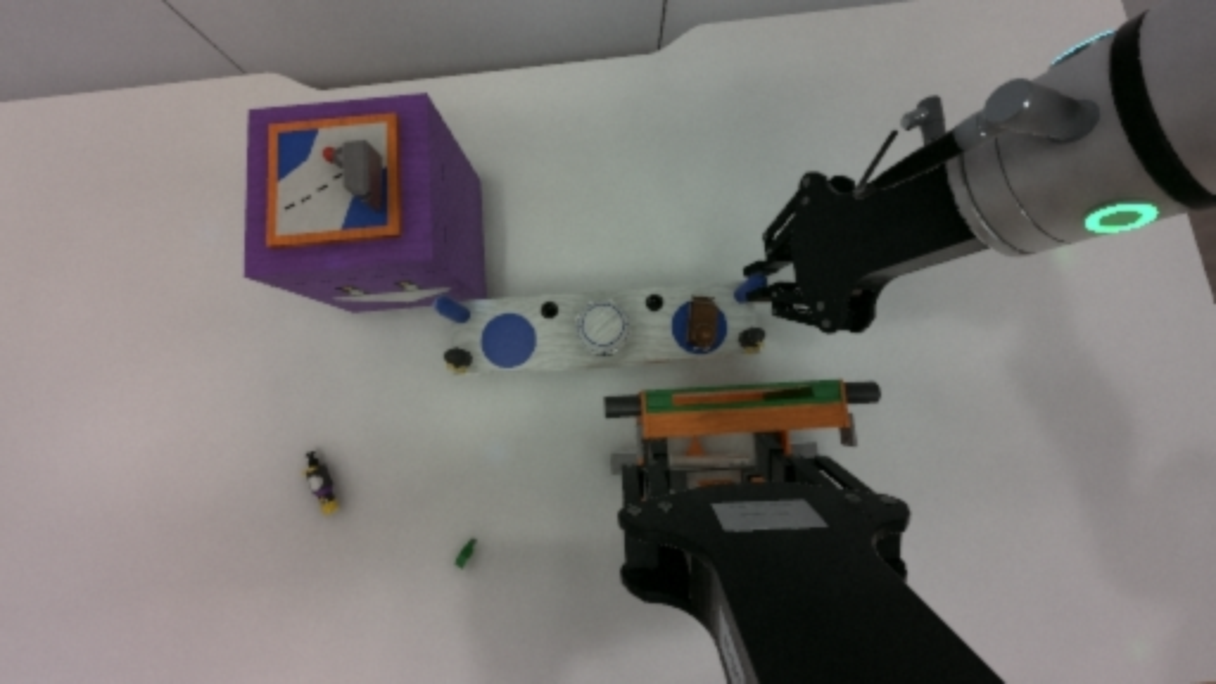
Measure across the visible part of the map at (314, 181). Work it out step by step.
Actual span: about 8.1 cm
Edges: (268, 185), (400, 176)
Span in the image = sqrt((400 - 268)^2 + (185 - 176)^2) = 132 px
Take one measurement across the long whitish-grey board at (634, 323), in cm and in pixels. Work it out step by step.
Actual span: about 23.0 cm
Edges: (451, 336), (755, 315)
Span in the image = sqrt((755 - 451)^2 + (336 - 315)^2) = 305 px
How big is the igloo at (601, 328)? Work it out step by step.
Actual span: about 3.7 cm
Edges: (584, 346), (622, 308)
Span in the image = sqrt((622 - 584)^2 + (346 - 308)^2) = 54 px
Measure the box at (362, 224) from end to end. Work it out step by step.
Actual span: about 15.2 cm
Edges: (351, 99), (370, 310)
Span in the image = sqrt((370 - 351)^2 + (310 - 99)^2) = 212 px
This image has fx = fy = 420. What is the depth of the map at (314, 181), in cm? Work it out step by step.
Distance = focal length * actual span / span in the image = 420 * 8.1 / 132 = 25.8 cm
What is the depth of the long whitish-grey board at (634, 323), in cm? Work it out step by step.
Distance = focal length * actual span / span in the image = 420 * 23.0 / 305 = 31.7 cm
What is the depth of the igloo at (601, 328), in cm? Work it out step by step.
Distance = focal length * actual span / span in the image = 420 * 3.7 / 54 = 28.8 cm
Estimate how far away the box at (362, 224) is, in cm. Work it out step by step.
Distance = focal length * actual span / span in the image = 420 * 15.2 / 212 = 30.1 cm
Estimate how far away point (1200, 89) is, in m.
0.097
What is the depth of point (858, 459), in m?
0.342
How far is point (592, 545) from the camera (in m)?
0.336
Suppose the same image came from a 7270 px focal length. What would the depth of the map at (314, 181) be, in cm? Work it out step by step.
Distance = focal length * actual span / span in the image = 7270 * 8.1 / 132 = 446.1 cm
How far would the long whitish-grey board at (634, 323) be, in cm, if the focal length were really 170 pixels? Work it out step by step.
Distance = focal length * actual span / span in the image = 170 * 23.0 / 305 = 12.8 cm
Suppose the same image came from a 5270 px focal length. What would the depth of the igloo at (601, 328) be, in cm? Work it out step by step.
Distance = focal length * actual span / span in the image = 5270 * 3.7 / 54 = 361.1 cm
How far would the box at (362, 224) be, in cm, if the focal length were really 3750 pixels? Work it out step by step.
Distance = focal length * actual span / span in the image = 3750 * 15.2 / 212 = 268.9 cm
